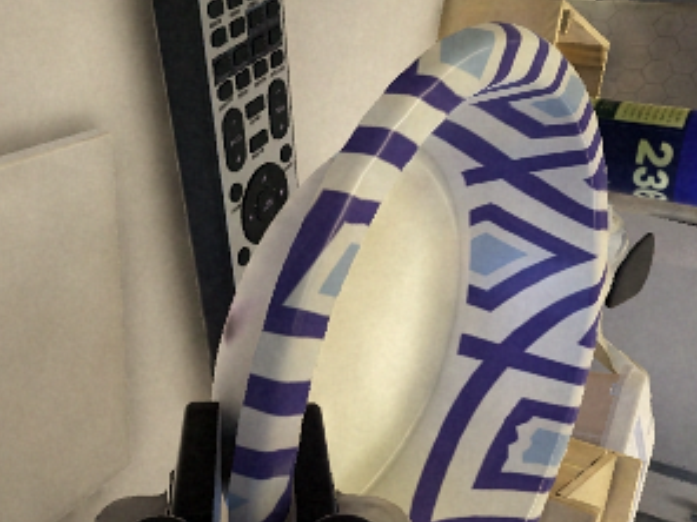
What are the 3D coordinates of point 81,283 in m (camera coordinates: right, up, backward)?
(-0.078, -0.007, -0.249)

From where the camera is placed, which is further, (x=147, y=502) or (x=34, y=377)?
(x=34, y=377)

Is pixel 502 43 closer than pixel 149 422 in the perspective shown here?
Yes

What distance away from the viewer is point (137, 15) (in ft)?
0.847

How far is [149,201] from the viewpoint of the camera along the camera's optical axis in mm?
283

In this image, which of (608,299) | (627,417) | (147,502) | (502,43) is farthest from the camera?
(608,299)

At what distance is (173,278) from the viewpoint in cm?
30.4

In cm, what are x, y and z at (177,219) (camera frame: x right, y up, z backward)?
(-6.0, 1.4, -29.9)

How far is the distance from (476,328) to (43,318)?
0.122 m

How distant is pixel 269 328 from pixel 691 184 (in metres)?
0.391

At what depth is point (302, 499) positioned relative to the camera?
5.42 inches

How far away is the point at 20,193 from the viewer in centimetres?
22.0

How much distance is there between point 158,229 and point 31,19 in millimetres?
89

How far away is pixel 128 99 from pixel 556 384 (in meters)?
0.151

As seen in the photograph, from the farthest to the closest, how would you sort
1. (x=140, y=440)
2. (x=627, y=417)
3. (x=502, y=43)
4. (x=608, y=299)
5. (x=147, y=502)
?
(x=608, y=299), (x=627, y=417), (x=140, y=440), (x=502, y=43), (x=147, y=502)

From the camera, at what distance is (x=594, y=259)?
9.41 inches

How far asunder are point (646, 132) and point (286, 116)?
0.247 meters

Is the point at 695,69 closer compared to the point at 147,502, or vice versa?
the point at 147,502

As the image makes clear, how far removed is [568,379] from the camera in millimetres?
249

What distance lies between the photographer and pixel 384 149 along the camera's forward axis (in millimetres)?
141

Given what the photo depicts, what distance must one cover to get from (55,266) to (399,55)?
9.82 inches

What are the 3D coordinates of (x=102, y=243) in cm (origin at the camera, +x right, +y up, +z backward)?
(-7.3, 0.5, -25.3)

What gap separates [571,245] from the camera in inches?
9.38
